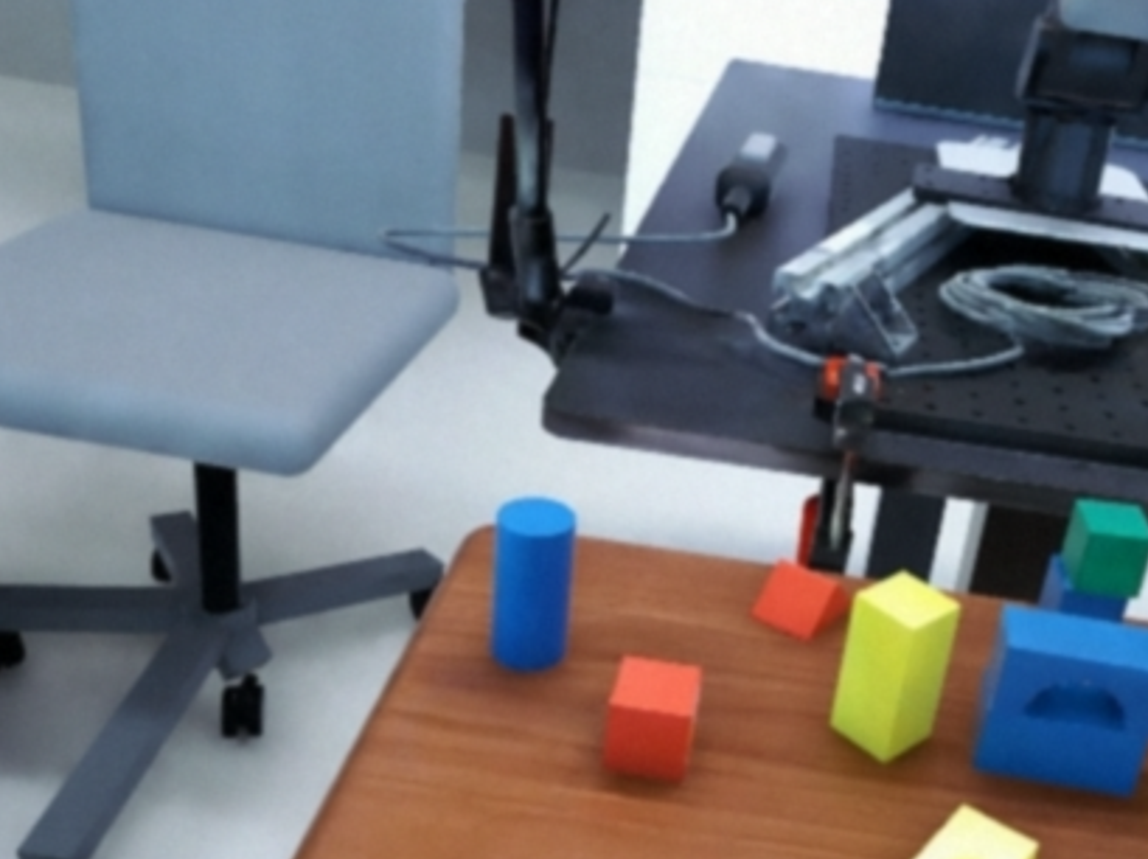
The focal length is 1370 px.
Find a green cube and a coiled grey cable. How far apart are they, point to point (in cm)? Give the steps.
Green cube: at (1096, 537), depth ≈ 57.0 cm
Coiled grey cable: at (1093, 293), depth ≈ 91.6 cm
Difference across the image ≈ 16.7 cm
Depth difference = 91.6 - 57.0 = 34.6 cm
Distance = √(difference across the image² + depth difference²) = √(16.7² + 34.6²) = 38.4 cm
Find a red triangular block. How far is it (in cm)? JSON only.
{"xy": [809, 602], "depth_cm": 57.9}
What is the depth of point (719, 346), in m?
0.809
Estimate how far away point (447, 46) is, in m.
1.550
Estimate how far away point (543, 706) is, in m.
0.513
